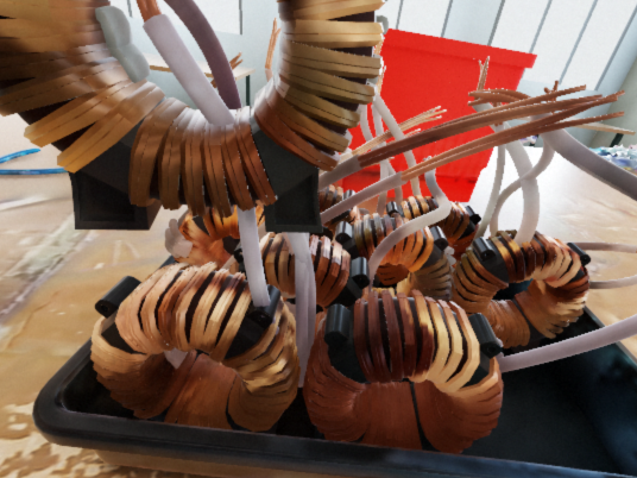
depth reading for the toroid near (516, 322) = 27.0 cm
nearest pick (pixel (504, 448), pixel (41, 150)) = pixel (504, 448)
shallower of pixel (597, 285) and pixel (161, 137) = pixel (161, 137)
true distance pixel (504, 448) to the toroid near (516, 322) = 10.5 cm
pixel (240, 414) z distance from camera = 17.4 cm
